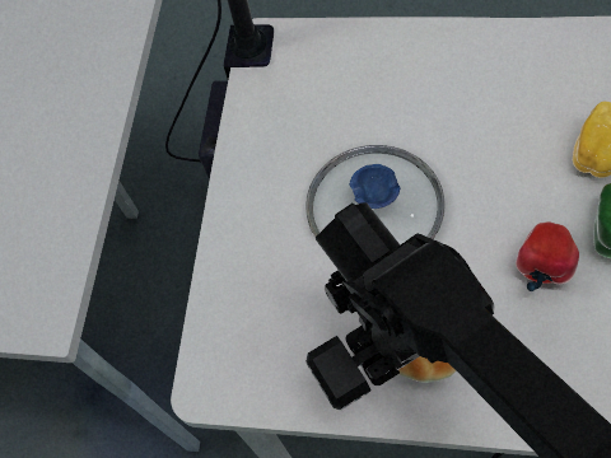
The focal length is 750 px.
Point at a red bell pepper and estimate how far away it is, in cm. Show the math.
Position in the image: (554, 253)
Edges: (518, 269), (573, 242)
Span in the image = √((573 − 518)² + (269 − 242)²) = 61 px
Real span ≈ 6.6 cm
Depth = focal length × real span / span in the image = 750 × 6.6 / 61 = 81.1 cm
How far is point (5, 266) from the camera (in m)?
0.98
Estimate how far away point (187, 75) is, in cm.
205.2
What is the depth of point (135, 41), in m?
1.13
